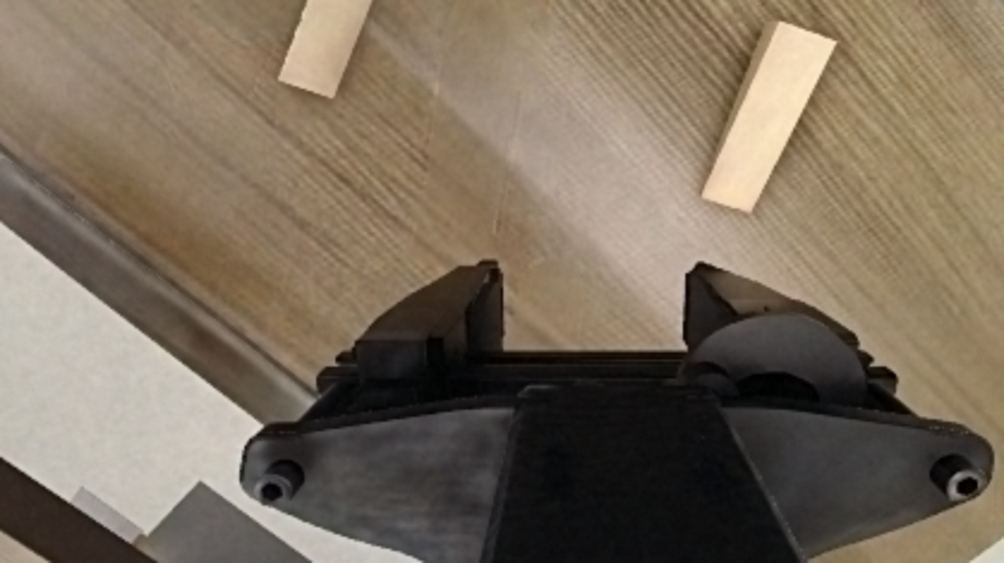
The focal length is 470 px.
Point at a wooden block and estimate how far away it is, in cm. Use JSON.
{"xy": [777, 94], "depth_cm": 22.6}
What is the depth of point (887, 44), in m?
0.236
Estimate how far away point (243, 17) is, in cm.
23.1
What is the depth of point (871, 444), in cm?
6.3
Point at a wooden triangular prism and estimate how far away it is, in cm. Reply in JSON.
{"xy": [329, 58], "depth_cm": 22.7}
